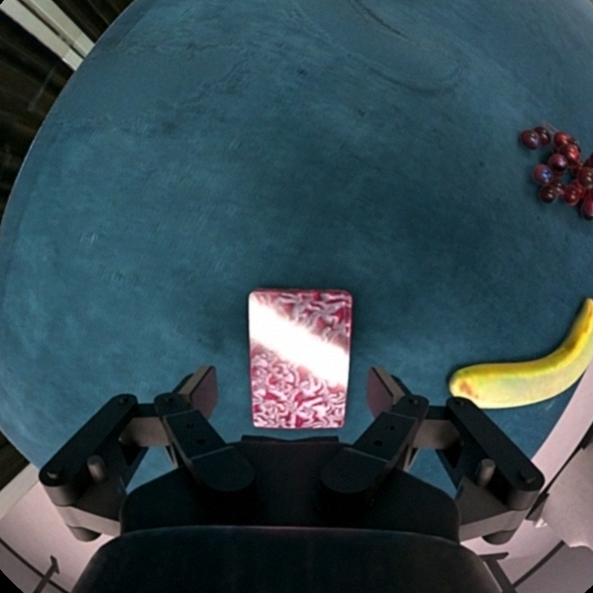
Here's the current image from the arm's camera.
Q1. From where this photo was taken, how far away is the yellow banana at x=526, y=386?
[A] 6.3 inches [B] 2.0 inches [C] 11.1 inches [D] 3.6 inches
A1. A

Q2. From where this photo was taken, how far away is the surface at x=300, y=152?
[A] 6.5 inches [B] 1.4 inches [C] 3.0 inches
A2. A

Q3. From where this photo was taken, how far away is the surface at x=378, y=246?
[A] 1.4 inches [B] 3.1 inches [C] 6.8 inches
A3. C

Q4. From where this photo was taken, how far away is the surface at x=467, y=63?
[A] 5.9 inches [B] 10.1 inches [C] 17.3 inches
A4. A

